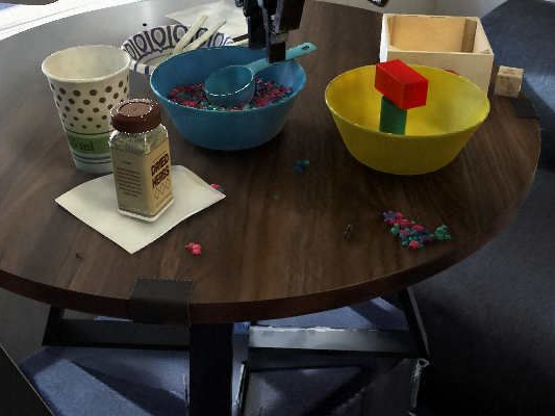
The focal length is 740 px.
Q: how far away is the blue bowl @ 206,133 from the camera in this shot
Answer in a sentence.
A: That's 79.3 cm.
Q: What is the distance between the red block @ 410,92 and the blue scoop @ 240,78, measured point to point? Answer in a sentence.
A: It's about 22.0 cm.
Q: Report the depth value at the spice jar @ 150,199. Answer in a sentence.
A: The camera is 69.0 cm from the spice jar @ 150,199.
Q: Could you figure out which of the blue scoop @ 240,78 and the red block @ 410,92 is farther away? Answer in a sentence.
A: I'd go with the blue scoop.
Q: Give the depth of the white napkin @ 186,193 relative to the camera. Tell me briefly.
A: Looks like 74.2 cm.
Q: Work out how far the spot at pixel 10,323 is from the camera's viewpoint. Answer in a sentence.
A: I'd say 168.8 cm.
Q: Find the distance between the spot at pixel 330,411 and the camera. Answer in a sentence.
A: It's about 111.0 cm away.
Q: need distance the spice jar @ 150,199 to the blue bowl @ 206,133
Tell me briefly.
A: About 13.3 cm.
